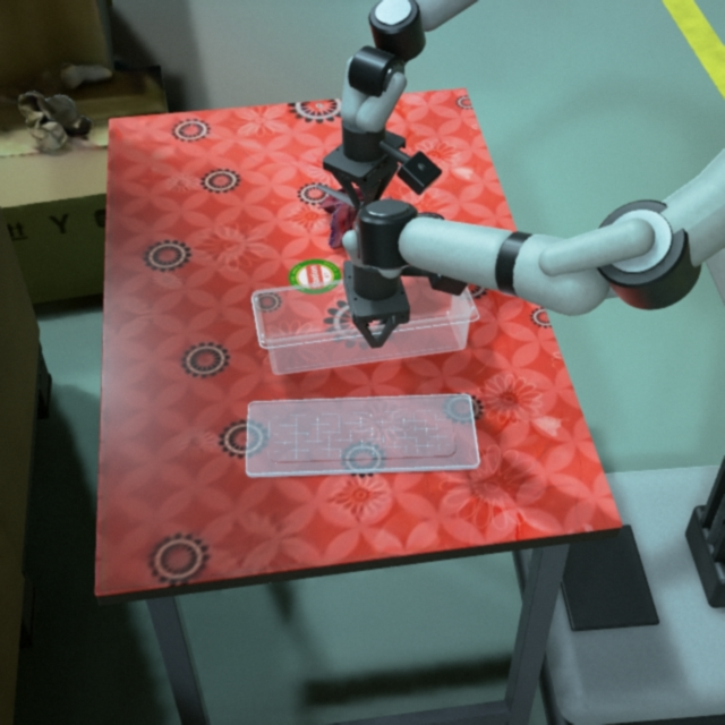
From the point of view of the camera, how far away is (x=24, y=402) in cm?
215.2

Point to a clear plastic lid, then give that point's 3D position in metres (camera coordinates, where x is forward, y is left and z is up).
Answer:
(412, 440), at (1.386, -0.063, -0.097)

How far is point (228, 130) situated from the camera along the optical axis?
72.51 inches

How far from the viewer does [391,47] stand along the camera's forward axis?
53.45 inches

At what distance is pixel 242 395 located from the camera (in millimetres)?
1442

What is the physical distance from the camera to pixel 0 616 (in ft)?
5.825

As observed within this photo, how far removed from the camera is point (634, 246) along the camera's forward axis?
984 mm

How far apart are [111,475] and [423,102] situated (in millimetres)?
894

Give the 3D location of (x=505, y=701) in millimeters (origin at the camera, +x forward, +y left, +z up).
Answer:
(1745, -226, -536)

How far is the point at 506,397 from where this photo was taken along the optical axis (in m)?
1.437

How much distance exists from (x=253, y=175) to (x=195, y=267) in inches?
9.04

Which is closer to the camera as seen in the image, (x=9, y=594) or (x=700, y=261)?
(x=700, y=261)

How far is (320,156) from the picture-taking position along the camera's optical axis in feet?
5.876

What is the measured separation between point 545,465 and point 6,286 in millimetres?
1205

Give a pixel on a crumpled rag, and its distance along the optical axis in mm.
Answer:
[53, 114], 2579 mm

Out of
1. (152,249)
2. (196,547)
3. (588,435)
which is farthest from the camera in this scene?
(152,249)

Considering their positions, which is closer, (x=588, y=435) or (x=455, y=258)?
(x=455, y=258)

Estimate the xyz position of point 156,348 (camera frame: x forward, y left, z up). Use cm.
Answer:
(150.2, 28.0, 1.9)

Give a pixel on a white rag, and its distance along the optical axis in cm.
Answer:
(82,73), 273.8 cm

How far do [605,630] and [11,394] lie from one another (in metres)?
1.146
